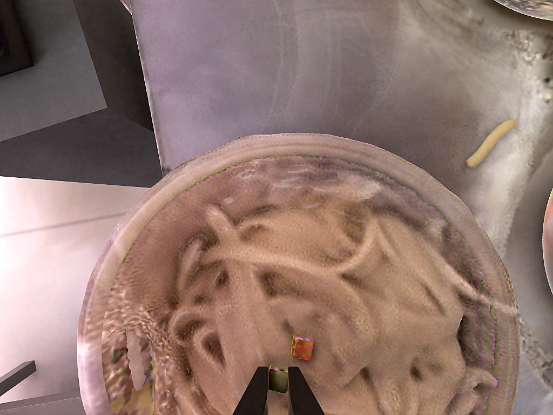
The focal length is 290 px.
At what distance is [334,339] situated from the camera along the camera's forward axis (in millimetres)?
123

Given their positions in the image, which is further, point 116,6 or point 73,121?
point 116,6

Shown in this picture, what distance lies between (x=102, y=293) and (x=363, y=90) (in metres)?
0.187

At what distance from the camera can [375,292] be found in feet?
0.412

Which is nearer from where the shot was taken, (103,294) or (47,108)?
(103,294)

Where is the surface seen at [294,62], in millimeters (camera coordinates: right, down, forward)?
(12, -95, 191)

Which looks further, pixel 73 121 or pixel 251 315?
pixel 73 121

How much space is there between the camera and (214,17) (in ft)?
0.624

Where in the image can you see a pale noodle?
[507,123]

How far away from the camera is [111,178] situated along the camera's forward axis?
0.392m

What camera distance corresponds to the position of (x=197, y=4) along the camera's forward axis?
7.48 inches

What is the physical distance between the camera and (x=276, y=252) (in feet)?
0.424

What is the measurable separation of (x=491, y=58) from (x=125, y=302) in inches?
10.23

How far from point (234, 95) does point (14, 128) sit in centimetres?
15.0

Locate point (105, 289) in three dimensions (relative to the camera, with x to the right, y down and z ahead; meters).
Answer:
(-0.075, 0.036, 0.127)

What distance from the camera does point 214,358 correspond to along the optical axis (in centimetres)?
13.2

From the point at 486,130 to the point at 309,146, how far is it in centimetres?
14.5

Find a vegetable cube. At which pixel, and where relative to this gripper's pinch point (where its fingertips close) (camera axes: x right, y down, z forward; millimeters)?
(298, 345), offset (9, -9, 6)

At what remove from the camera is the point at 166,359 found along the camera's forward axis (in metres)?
0.146
